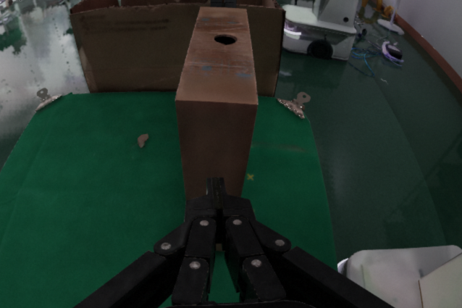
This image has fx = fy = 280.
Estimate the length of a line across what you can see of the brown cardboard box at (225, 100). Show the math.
Physical size: about 5.1 cm
Edge pixels: (175, 104), (257, 99)
Size in pixels = sqrt((257 - 175)^2 + (104 - 99)^2) = 82 px
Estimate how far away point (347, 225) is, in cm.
116.5
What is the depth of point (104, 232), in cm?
37.8
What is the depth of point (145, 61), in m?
0.505
